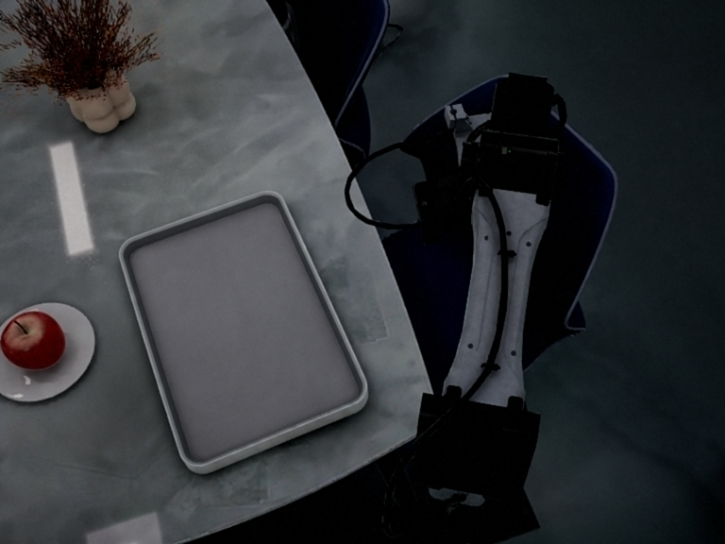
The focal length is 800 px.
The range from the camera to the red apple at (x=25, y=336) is 1109 mm.
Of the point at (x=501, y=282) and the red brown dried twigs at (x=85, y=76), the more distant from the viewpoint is the red brown dried twigs at (x=85, y=76).
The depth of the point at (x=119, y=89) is 1349 mm.
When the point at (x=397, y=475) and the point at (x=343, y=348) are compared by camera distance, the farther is the point at (x=343, y=348).
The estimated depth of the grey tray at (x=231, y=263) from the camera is 1227 mm.
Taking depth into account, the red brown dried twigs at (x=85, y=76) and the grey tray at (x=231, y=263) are 387 mm apart.
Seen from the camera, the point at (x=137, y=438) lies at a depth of 1104 mm.
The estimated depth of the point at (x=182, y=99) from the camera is 1430 mm.
